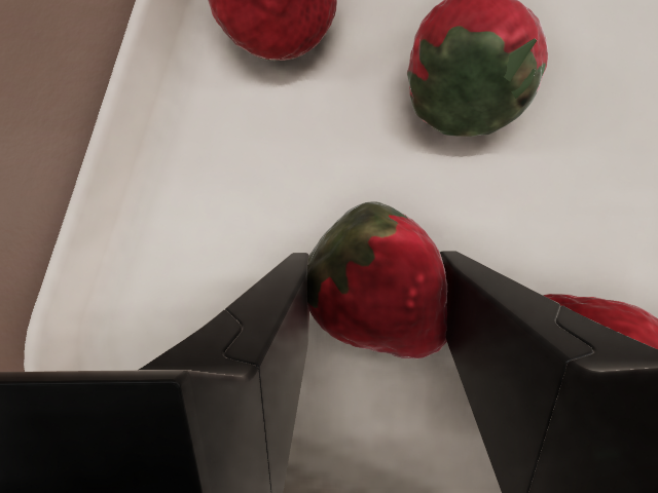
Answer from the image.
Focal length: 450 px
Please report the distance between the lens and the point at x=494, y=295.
81 mm

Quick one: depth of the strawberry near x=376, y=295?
89 mm

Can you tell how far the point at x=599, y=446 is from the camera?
55 mm

